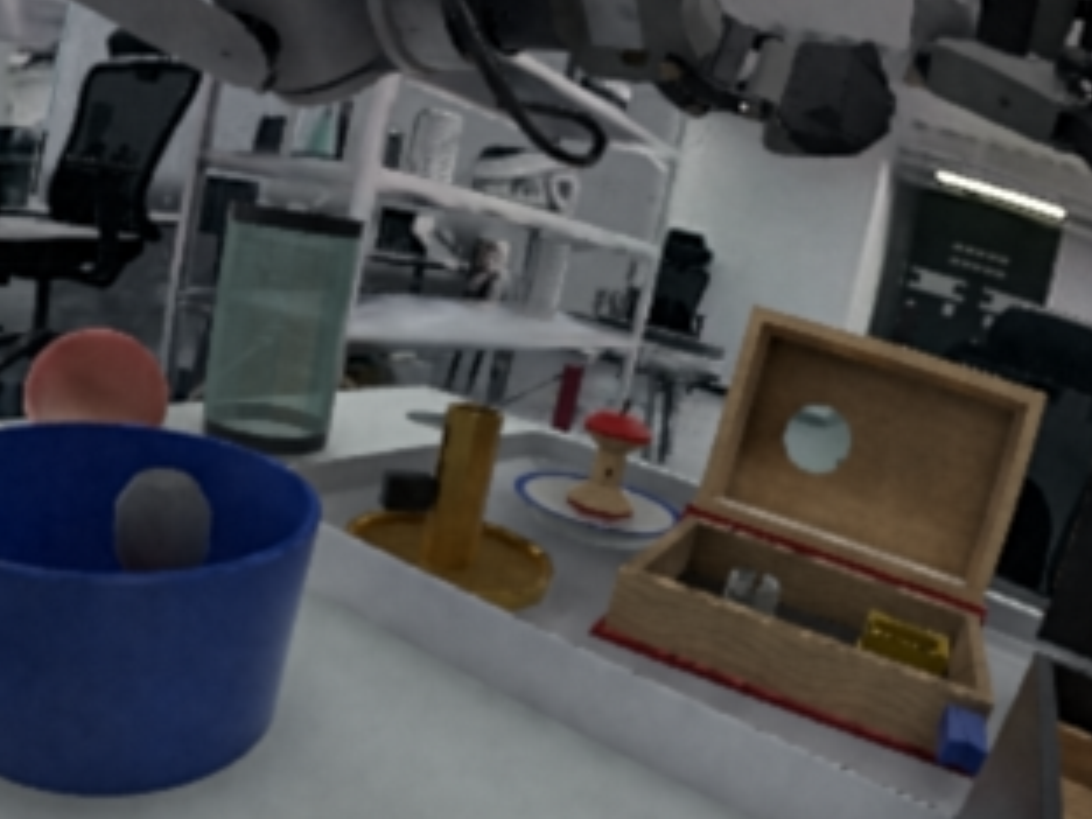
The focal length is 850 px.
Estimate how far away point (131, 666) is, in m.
0.18
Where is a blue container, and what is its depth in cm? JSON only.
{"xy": [145, 701], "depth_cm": 18.7}
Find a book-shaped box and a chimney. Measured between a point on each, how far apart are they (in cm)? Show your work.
Book-shaped box: pixel (722, 610), depth ≈ 31.6 cm
Chimney: pixel (295, 274), depth ≈ 45.8 cm
Gap in the image plane ≈ 26.4 cm
Depth gap = 45.8 - 31.6 = 14.2 cm
Distance = √(gap in the image plane² + depth gap²) = √(26.4² + 14.2²) = 30.0 cm
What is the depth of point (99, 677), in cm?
17.8
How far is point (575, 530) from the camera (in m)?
0.44
